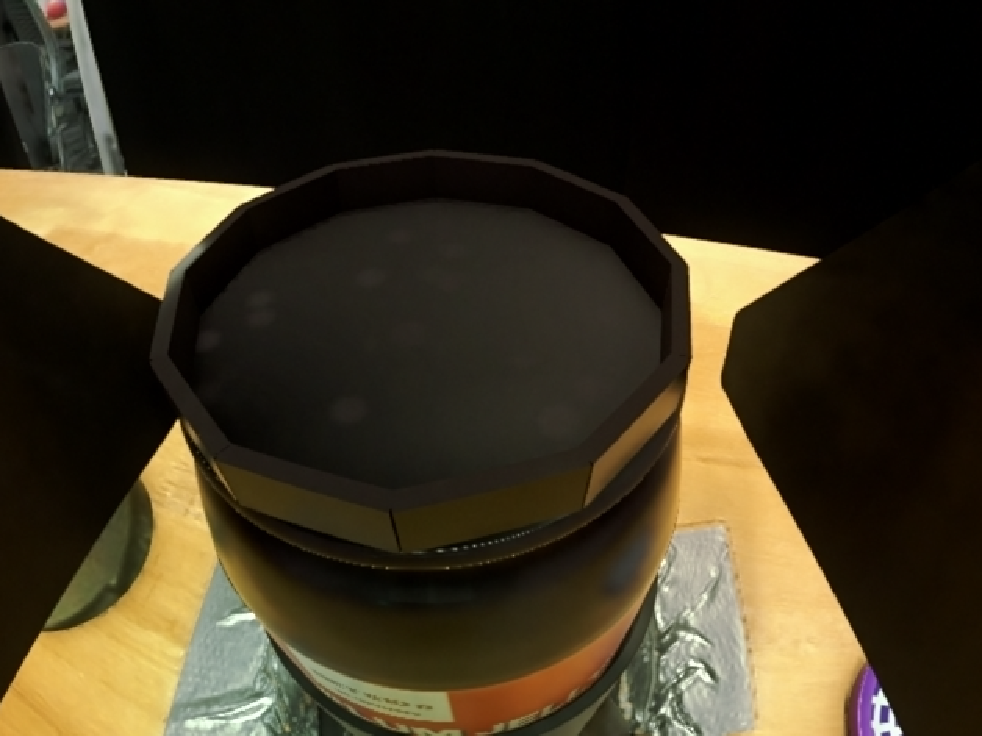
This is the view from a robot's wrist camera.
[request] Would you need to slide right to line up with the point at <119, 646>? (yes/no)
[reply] No
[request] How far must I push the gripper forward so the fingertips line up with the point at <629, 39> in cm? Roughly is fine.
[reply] Around 42 cm
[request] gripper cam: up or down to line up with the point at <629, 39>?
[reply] Up
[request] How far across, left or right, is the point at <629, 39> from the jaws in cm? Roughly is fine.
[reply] Right by 12 cm
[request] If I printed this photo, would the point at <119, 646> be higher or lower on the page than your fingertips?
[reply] Lower
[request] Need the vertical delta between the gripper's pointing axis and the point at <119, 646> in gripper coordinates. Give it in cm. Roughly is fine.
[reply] Down by 12 cm
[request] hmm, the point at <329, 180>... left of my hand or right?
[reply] Left
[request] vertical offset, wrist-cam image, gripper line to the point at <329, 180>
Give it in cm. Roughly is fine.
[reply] Up by 2 cm
